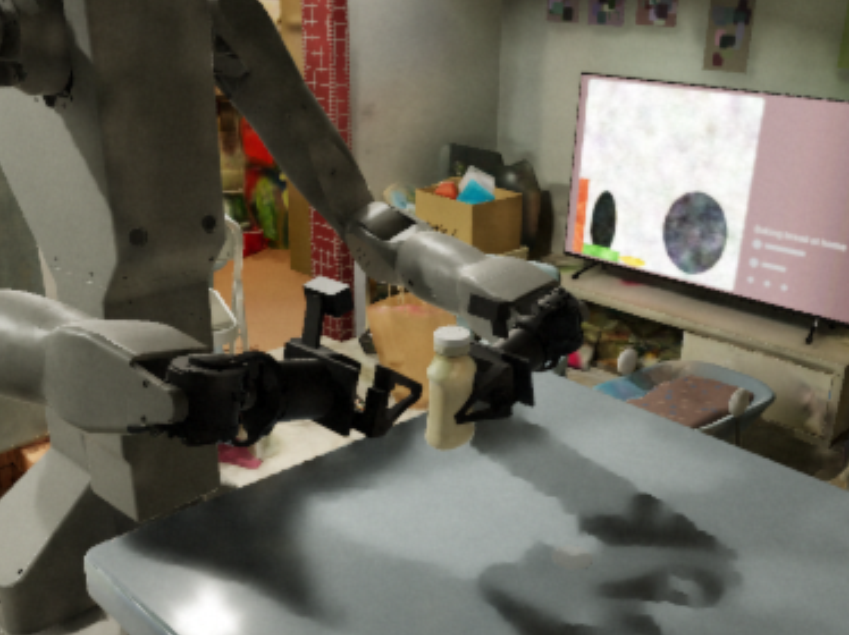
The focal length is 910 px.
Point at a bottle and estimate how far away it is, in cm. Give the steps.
Position in the image: (450, 393)
Endpoints: (448, 451), (452, 356)
Size in the image = √((452 − 448)² + (451 − 356)²) = 95 px
Actual size ≈ 11.2 cm
Depth = focal length × actual size ÷ size in the image = 910 × 11.2 ÷ 95 = 107.3 cm
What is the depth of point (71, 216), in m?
1.352
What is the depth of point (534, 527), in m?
1.087
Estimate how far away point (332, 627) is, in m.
0.905
